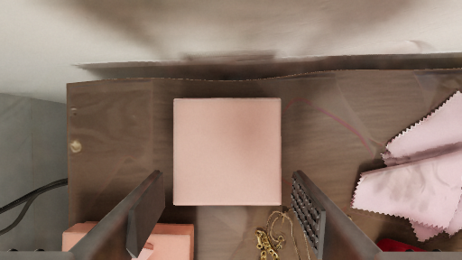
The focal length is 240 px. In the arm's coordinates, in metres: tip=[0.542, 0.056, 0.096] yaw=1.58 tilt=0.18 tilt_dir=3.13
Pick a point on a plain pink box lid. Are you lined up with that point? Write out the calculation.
Plain pink box lid: pixel (224, 140)
Spot straight below the gripper: (228, 186)
Error right in the image: about -0.002 m
Error up in the image: about 0.031 m
Image right, in the arm's axes = (cos(yaw), sin(yaw)) = (cos(1.58), sin(1.58)) = (-0.009, 1.000)
Image up, in the arm's axes = (-sin(yaw), cos(yaw)) = (-1.000, -0.009)
Move = error right * image right + error up * image up = -0.002 * (-0.009, 1.000) + 0.031 * (-1.000, -0.009) = (-0.031, -0.002) m
New position = tip + move = (0.542, 0.056) + (-0.031, -0.002) = (0.511, 0.054) m
Distance to move = sqrt((-0.031)^2 + (-0.002)^2) = 0.031 m
Lined up (within 0.02 m)? 0.031 >= 0.02, so no
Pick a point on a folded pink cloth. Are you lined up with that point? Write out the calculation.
Folded pink cloth: pixel (415, 183)
Spot straight below the gripper: (228, 186)
Error right in the image: about 0.144 m
Error up in the image: about -0.003 m
Image right, in the arm's axes = (cos(yaw), sin(yaw)) = (cos(1.58), sin(1.58)) = (-0.009, 1.000)
Image up, in the arm's axes = (-sin(yaw), cos(yaw)) = (-1.000, -0.009)
Move = error right * image right + error up * image up = 0.144 * (-0.009, 1.000) + (-0.003) * (-1.000, -0.009) = (0.002, 0.144) m
New position = tip + move = (0.542, 0.056) + (0.002, 0.144) = (0.544, 0.200) m
Distance to move = sqrt(0.002^2 + 0.144^2) = 0.144 m
Lined up (within 0.02 m)? 0.144 >= 0.02, so no
